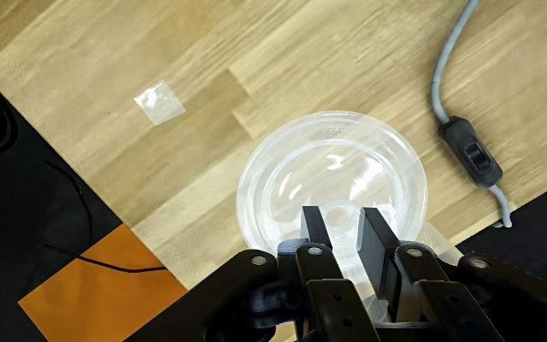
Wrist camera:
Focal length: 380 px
Q: The lamp power cord seen at [461, 20]: more than 18 centimeters from the lens or not?
(A) No (B) Yes
A: B
Q: How far back from the lens is the grey inline switch cable seen at [502, 203]?
(A) 30.9 centimeters (B) 63.9 centimeters
A: A
Q: Distance, the grey inline switch cable seen at [502, 203] to the small translucent square seen at [156, 103]?
(A) 13.2 centimeters (B) 28.7 centimeters (C) 62.4 centimeters (D) 6.1 centimeters
A: B
Q: Using depth, how far is the lamp power cord seen at [461, 20] from pixel [48, 209]?
(A) 206.3 centimeters (B) 119.0 centimeters (C) 68.6 centimeters
A: B
